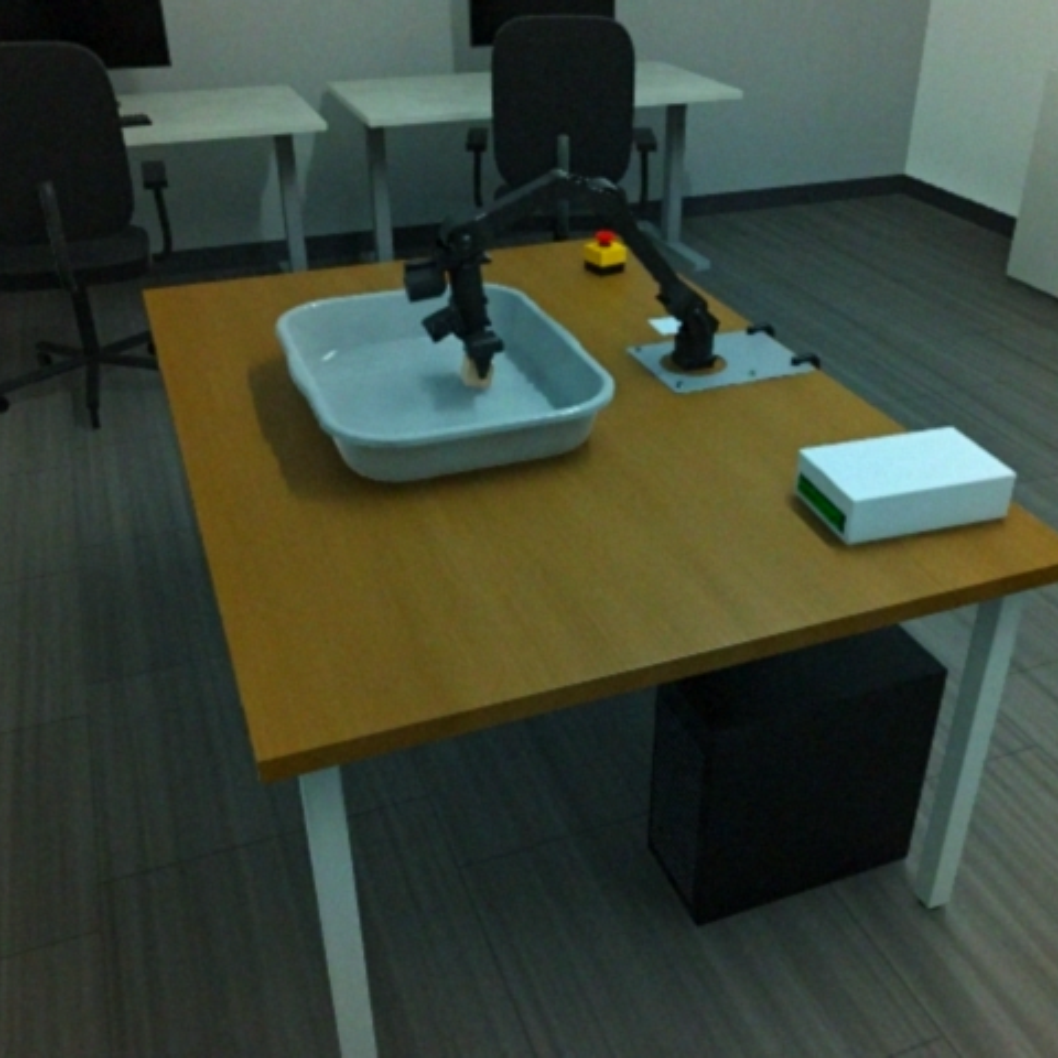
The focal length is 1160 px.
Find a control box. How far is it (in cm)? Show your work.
Position in the image: (907, 466)
Opposite edges: (802, 500), (1007, 469)
Size in the image = √((1007 - 802)² + (500 - 469)²) = 207 px
Physical size ≈ 29.1 cm
Depth = focal length · physical size / size in the image = 1160 · 29.1 / 207 = 163.1 cm
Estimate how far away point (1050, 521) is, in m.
3.14
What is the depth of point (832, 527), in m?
1.65
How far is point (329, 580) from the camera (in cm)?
153.8
